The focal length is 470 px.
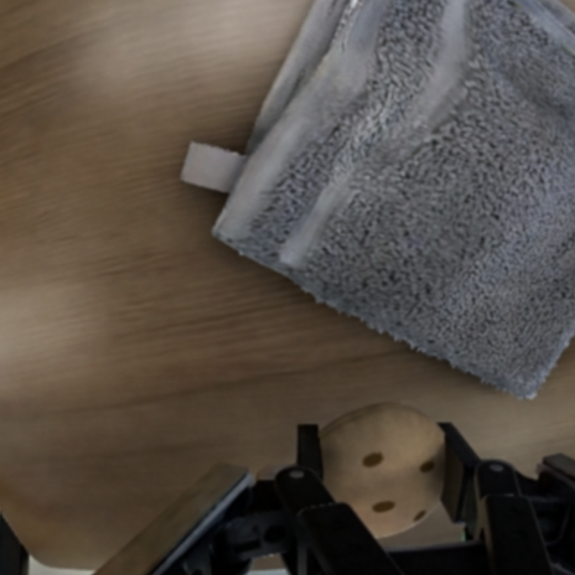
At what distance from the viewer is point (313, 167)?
7.04 inches

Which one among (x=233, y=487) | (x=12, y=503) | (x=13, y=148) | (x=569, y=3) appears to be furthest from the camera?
(x=12, y=503)

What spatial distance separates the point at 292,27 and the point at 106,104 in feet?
0.296

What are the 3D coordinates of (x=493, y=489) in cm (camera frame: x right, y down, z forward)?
(5.3, 5.1, 10.4)

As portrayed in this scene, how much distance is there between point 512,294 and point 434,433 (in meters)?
0.085

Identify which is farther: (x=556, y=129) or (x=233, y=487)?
(x=556, y=129)

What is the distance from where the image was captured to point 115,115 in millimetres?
198

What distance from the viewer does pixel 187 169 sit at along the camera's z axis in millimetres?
184

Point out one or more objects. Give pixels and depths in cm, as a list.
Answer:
- grey towel (380, 203): 18.4 cm

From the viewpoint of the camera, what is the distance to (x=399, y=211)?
0.184 metres

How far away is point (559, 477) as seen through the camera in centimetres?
10.4

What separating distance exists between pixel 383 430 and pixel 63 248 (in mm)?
178

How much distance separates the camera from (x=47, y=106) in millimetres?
197

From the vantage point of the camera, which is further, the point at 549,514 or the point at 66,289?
the point at 66,289

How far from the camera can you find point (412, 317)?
193mm

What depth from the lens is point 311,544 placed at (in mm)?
85

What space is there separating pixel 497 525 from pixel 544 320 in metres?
0.134

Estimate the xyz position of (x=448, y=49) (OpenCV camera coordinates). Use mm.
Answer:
(67, -106, 178)
